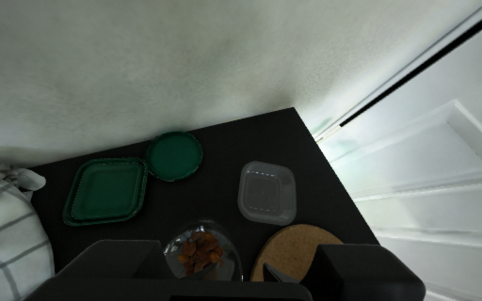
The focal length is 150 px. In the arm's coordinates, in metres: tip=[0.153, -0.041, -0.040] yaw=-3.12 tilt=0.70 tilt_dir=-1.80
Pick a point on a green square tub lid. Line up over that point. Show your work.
Green square tub lid: pixel (120, 201)
Going straight down, the gripper lands at: (238, 263)
Offset right in the image ≈ -0.156 m
Offset up in the image ≈ 0.059 m
Image right, in the arm's axes = (cos(yaw), sin(yaw)) = (cos(-3.12), sin(-3.12)) = (-1.000, -0.022)
Image up, in the arm's axes = (-sin(yaw), cos(yaw)) = (0.022, -1.000)
Move = offset right · image right + offset up · image up = -0.156 · (-1.000, -0.022) + 0.059 · (0.022, -1.000) = (0.157, -0.056) m
Target = tip + move = (0.153, -0.041) + (0.157, -0.056) = (0.310, -0.097) m
Length of the move = √(0.157² + (-0.056)²) = 0.167 m
Lined up already (within 0.02 m)? 0.167 ≥ 0.02, so no
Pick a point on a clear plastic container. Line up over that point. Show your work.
Clear plastic container: pixel (263, 186)
Going straight down, the gripper lands at: (238, 263)
Offset right in the image ≈ 0.057 m
Offset up in the image ≈ 0.091 m
Image right, in the arm's axes = (cos(yaw), sin(yaw)) = (cos(-3.12), sin(-3.12)) = (-1.000, -0.022)
Image up, in the arm's axes = (-sin(yaw), cos(yaw)) = (0.022, -1.000)
Move = offset right · image right + offset up · image up = 0.057 · (-1.000, -0.022) + 0.091 · (0.022, -1.000) = (-0.055, -0.092) m
Target = tip + move = (0.153, -0.041) + (-0.055, -0.092) = (0.098, -0.133) m
Length of the move = √((-0.055)² + (-0.092)²) = 0.107 m
Lined up already (within 0.02 m)? 0.107 ≥ 0.02, so no
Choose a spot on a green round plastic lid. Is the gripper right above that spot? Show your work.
Green round plastic lid: pixel (186, 151)
Going straight down, the gripper lands at: (238, 263)
Offset right in the image ≈ -0.079 m
Offset up in the image ≈ 0.145 m
Image right, in the arm's axes = (cos(yaw), sin(yaw)) = (cos(-3.12), sin(-3.12)) = (-1.000, -0.022)
Image up, in the arm's axes = (-sin(yaw), cos(yaw)) = (0.022, -1.000)
Move = offset right · image right + offset up · image up = -0.079 · (-1.000, -0.022) + 0.145 · (0.022, -1.000) = (0.082, -0.143) m
Target = tip + move = (0.153, -0.041) + (0.082, -0.143) = (0.235, -0.184) m
Length of the move = √(0.082² + (-0.143)²) = 0.165 m
Lined up (within 0.02 m)? 0.165 ≥ 0.02, so no
